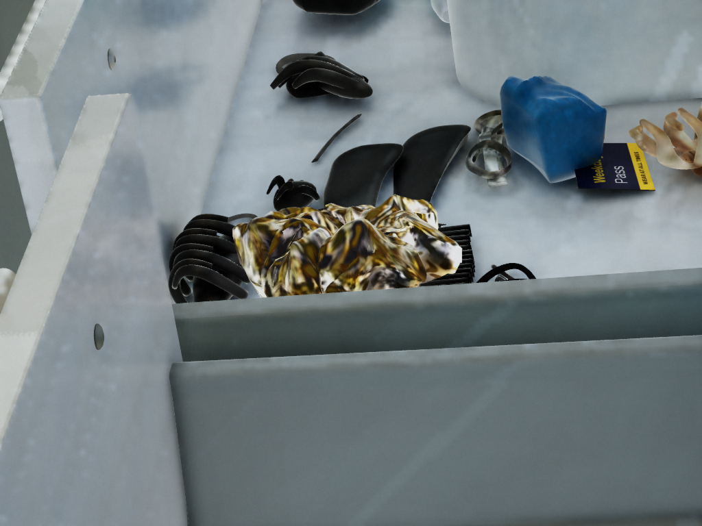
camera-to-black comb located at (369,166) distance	1.196 metres
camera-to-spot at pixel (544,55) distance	1.225 metres
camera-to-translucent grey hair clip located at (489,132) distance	1.207 metres
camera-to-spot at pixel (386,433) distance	0.942 metres
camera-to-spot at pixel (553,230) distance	1.132 metres
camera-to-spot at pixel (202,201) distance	1.201 metres
